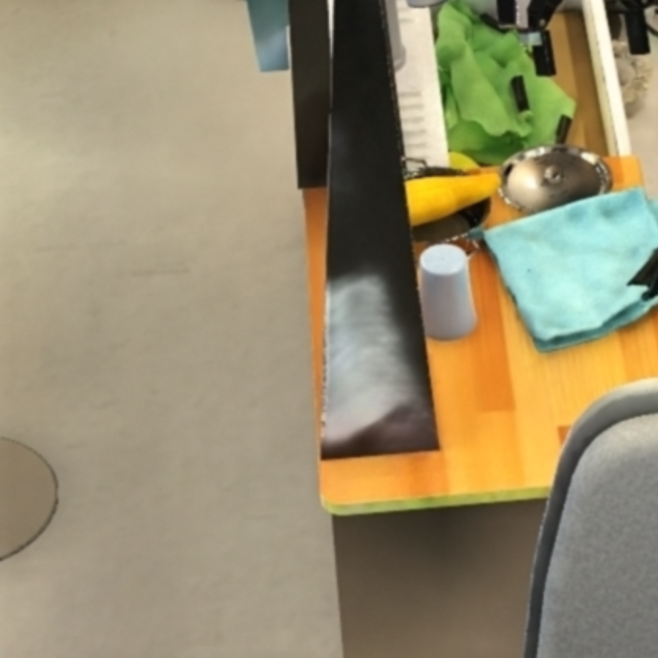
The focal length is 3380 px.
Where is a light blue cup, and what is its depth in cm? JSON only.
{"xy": [448, 265], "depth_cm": 269.2}
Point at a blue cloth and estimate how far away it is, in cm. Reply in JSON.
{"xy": [629, 237], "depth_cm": 280.8}
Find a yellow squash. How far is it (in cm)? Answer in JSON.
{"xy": [445, 191], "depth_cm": 279.1}
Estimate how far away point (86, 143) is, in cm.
384.0
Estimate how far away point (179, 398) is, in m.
3.512
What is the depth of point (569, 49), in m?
3.154
